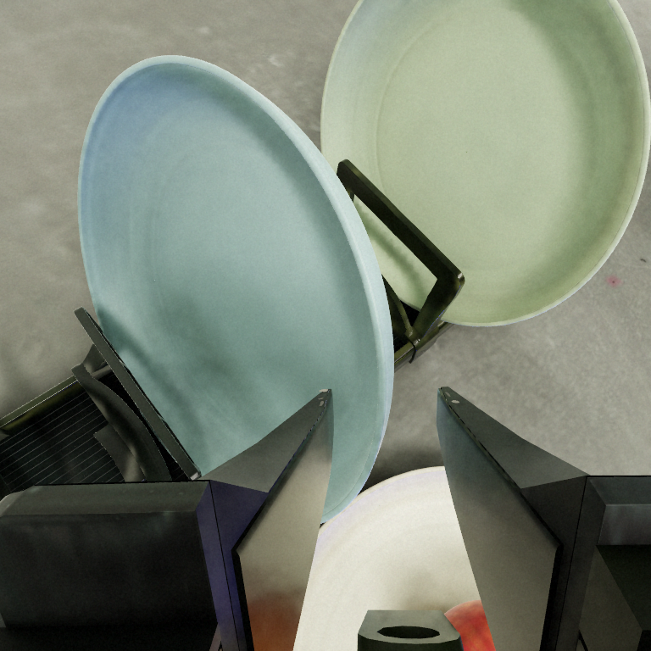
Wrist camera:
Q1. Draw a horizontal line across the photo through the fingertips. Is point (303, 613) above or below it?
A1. below

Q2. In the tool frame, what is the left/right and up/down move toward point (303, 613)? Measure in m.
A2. left 0.04, then down 0.15

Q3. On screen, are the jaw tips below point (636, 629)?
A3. no

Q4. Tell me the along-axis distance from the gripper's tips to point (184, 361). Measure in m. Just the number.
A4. 0.12

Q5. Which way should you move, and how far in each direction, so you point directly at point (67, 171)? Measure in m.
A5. left 0.22, then up 0.05

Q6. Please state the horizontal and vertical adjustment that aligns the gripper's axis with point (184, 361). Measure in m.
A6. left 0.11, then down 0.05

